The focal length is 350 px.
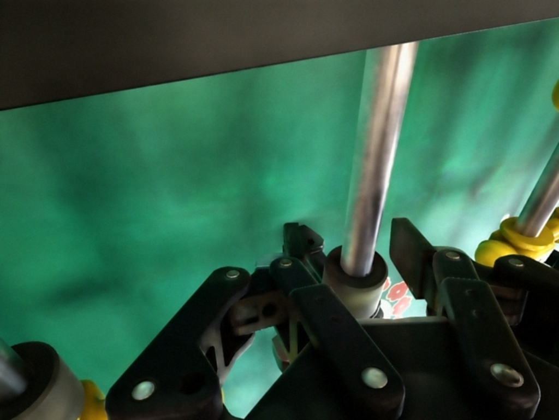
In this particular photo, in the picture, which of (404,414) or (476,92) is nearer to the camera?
(404,414)

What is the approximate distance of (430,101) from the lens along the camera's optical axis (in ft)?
0.787

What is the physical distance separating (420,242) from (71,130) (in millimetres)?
157

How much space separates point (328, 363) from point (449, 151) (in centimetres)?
25.5

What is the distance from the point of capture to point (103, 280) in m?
0.209

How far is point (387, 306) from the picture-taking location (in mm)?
399

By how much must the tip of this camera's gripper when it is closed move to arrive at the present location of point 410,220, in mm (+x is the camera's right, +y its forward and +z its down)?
(89, 146, -3)

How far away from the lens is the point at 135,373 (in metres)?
0.077

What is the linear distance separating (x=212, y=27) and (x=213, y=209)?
16.4 centimetres

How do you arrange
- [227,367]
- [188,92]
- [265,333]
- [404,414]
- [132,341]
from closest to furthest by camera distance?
1. [404,414]
2. [227,367]
3. [188,92]
4. [132,341]
5. [265,333]

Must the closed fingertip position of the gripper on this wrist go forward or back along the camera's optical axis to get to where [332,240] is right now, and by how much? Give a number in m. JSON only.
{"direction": "forward", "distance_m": 0.114}

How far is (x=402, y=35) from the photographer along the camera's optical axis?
2.78 inches

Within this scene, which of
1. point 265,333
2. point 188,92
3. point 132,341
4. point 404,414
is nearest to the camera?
point 404,414

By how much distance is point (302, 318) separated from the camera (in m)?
0.090

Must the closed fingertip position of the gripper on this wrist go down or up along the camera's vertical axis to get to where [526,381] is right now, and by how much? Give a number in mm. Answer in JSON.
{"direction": "down", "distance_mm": 20}

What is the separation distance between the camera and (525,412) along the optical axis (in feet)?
0.209

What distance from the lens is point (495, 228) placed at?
402 millimetres

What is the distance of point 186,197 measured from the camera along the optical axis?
0.200 meters

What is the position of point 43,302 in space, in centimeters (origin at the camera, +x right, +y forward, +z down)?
(-13.6, 20.0, 5.3)

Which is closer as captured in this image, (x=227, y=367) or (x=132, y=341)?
(x=227, y=367)

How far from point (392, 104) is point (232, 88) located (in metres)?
0.089

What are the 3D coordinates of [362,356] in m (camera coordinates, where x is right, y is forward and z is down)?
(0.018, 0.074, 0.031)

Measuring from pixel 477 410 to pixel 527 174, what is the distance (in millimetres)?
373

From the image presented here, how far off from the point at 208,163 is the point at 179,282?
9.2cm

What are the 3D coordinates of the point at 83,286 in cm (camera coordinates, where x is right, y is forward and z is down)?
(-11.6, 20.5, 4.6)

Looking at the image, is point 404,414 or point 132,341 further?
point 132,341

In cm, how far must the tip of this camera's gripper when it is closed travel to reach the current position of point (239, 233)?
8.7
